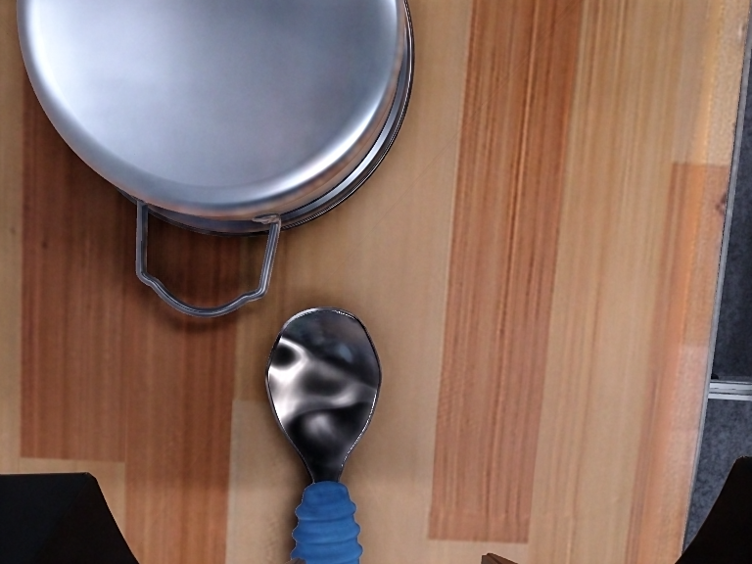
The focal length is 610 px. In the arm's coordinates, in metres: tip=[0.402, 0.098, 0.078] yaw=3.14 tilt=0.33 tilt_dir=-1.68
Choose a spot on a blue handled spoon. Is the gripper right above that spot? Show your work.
Blue handled spoon: at (306, 399)
Spot straight below the gripper: (385, 504)
Offset right in the image ≈ -0.022 m
Offset up in the image ≈ 0.034 m
Image right, in the arm's axes = (cos(yaw), sin(yaw)) = (cos(3.14), sin(3.14)) = (-1.000, 0.002)
Image up, in the arm's axes = (-sin(yaw), cos(yaw)) = (-0.002, -1.000)
Move = offset right * image right + offset up * image up = -0.022 * (-1.000, 0.002) + 0.034 * (-0.002, -1.000) = (0.022, -0.034) m
New position = tip + move = (0.402, 0.098) + (0.022, -0.034) = (0.424, 0.064) m
Distance to move = sqrt(0.022^2 + (-0.034)^2) = 0.040 m
Lined up (within 0.02 m)? 0.040 >= 0.02, so no
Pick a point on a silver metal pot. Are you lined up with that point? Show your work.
Silver metal pot: at (297, 135)
Spot straight below the gripper: (385, 504)
Offset right in the image ≈ -0.020 m
Offset up in the image ≈ 0.105 m
Image right, in the arm's axes = (cos(yaw), sin(yaw)) = (cos(3.14), sin(3.14)) = (-1.000, 0.002)
Image up, in the arm's axes = (-sin(yaw), cos(yaw)) = (-0.002, -1.000)
Move = offset right * image right + offset up * image up = -0.020 * (-1.000, 0.002) + 0.105 * (-0.002, -1.000) = (0.020, -0.105) m
New position = tip + move = (0.402, 0.098) + (0.020, -0.105) = (0.422, -0.007) m
Distance to move = sqrt(0.020^2 + (-0.105)^2) = 0.107 m
Lined up (within 0.02 m)? 0.107 >= 0.02, so no
